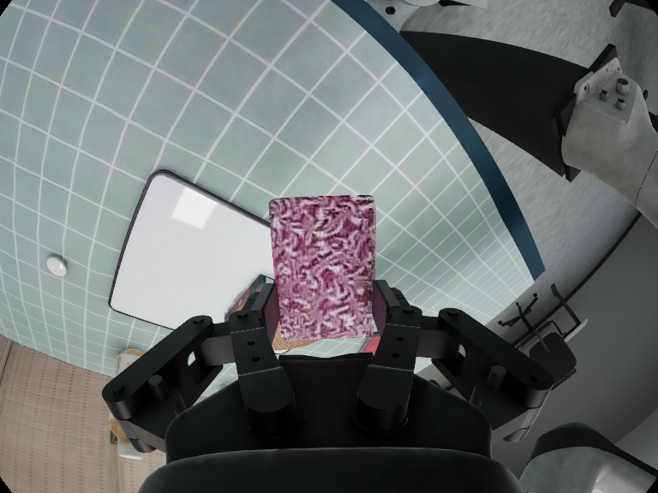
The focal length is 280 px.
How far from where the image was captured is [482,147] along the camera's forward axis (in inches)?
10.74

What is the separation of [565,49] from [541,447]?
5.752 ft

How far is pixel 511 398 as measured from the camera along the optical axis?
0.062 metres

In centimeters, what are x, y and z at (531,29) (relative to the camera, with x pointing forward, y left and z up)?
(74.1, -93.0, 99.6)

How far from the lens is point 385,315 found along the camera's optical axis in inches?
4.73

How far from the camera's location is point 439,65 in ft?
1.584

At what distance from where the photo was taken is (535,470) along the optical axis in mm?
161

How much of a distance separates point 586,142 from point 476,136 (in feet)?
0.635

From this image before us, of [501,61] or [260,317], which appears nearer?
[260,317]

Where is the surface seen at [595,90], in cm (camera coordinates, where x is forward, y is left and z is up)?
(21.8, -38.6, 22.6)

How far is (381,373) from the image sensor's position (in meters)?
0.062

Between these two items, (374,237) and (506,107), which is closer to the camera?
(374,237)

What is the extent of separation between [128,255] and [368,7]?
0.321 m

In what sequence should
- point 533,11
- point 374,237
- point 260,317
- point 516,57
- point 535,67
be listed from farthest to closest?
point 533,11
point 516,57
point 535,67
point 374,237
point 260,317

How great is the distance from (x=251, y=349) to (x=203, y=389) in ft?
0.130

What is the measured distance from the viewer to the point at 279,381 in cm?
6.0

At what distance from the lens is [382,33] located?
0.567 ft
